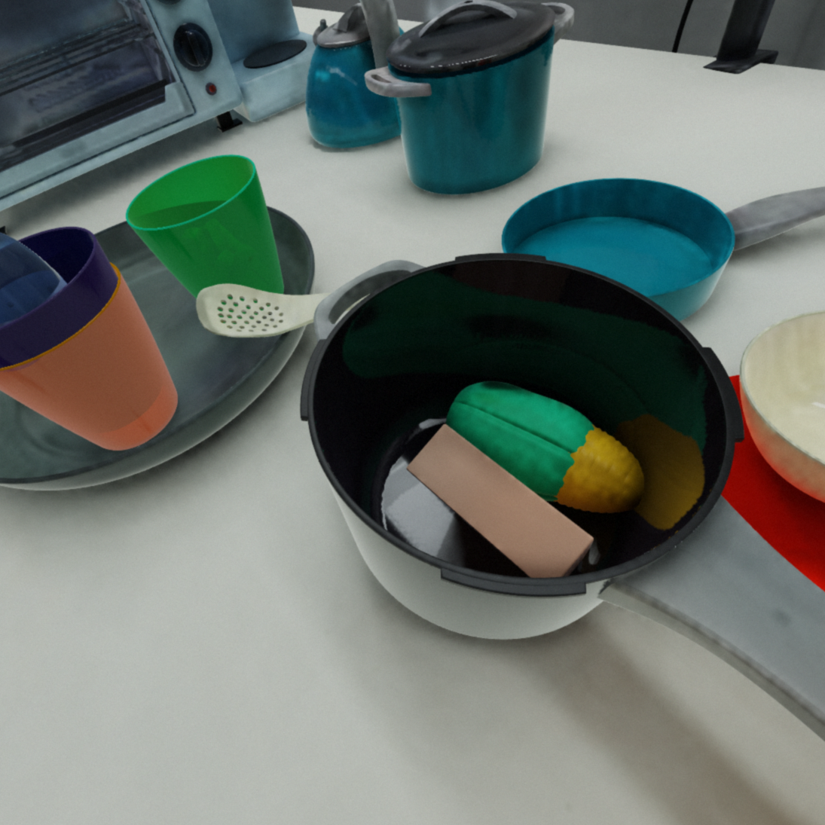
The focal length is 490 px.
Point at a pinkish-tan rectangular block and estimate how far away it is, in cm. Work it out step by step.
Location: (511, 508)
Opposite edges: (421, 449), (575, 568)
Size in the image = √((575 - 421)² + (568 - 449)²) = 195 px
Real size ≈ 4.7 cm
Depth = focal length × real size / size in the image = 490 × 4.7 / 195 = 11.8 cm
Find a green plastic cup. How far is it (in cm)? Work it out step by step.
Location: (212, 212)
Opposite edges: (150, 249), (269, 220)
Size in the image = √((269 - 150)² + (249 - 220)²) = 122 px
Real size ≈ 6.7 cm
Depth = focal length × real size / size in the image = 490 × 6.7 / 122 = 26.9 cm
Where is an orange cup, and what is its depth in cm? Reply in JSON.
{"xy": [101, 401], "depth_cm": 22.8}
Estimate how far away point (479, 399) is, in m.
0.188
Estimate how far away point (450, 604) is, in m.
0.134
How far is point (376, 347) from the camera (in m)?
0.182
